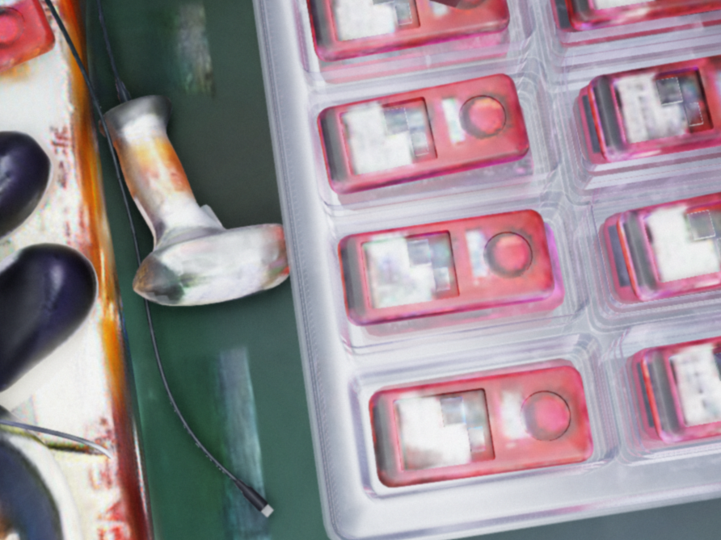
From where the picture was taken, the spot at pixel (415,475) is about 0.60 m away.
The segment joining the white scanner at (195,238) and the dark mouse at (22,332) has a length of 0.11 m.
In this photo, of the spot at pixel (705,371) and the spot at pixel (175,198), the one closer to the camera is the spot at pixel (705,371).
Relative to the camera, the spot at pixel (699,408) sits at a depth of 0.61 m.
